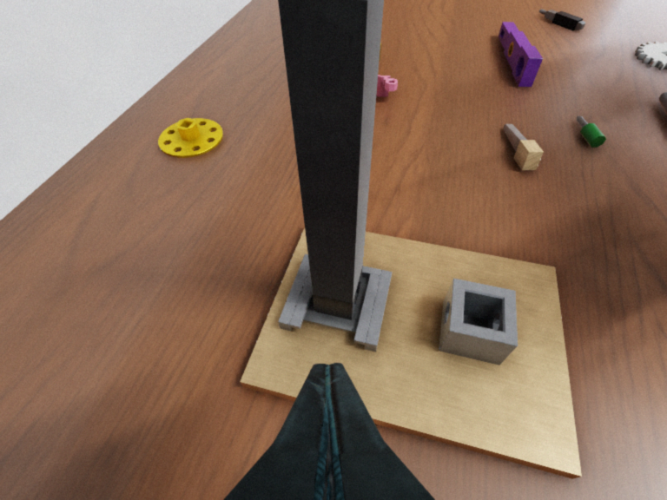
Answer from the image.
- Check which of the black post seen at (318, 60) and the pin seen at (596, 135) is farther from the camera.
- I'd go with the pin.
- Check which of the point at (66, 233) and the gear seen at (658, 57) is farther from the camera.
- I'd go with the gear seen at (658, 57).
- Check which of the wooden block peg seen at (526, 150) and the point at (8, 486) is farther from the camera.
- I'd go with the wooden block peg seen at (526, 150).
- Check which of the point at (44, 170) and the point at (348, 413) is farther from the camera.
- I'd go with the point at (44, 170).
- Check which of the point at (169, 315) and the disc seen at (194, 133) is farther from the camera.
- I'd go with the disc seen at (194, 133).
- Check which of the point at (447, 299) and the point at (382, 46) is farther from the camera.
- I'd go with the point at (382, 46).
